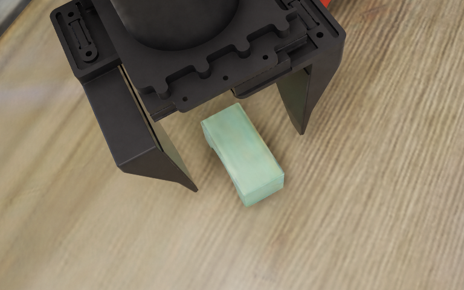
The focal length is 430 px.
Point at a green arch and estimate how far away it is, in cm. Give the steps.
Pixel: (222, 131)
Edges: (219, 111), (268, 195)
Apparent size = sqrt((268 - 219)^2 + (195 - 111)^2) = 97 px
Physical size ≈ 6.5 cm
Depth = focal length * physical size / apparent size = 430 * 6.5 / 97 = 28.8 cm
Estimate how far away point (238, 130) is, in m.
0.28
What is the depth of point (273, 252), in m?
0.28
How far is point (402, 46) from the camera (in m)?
0.34
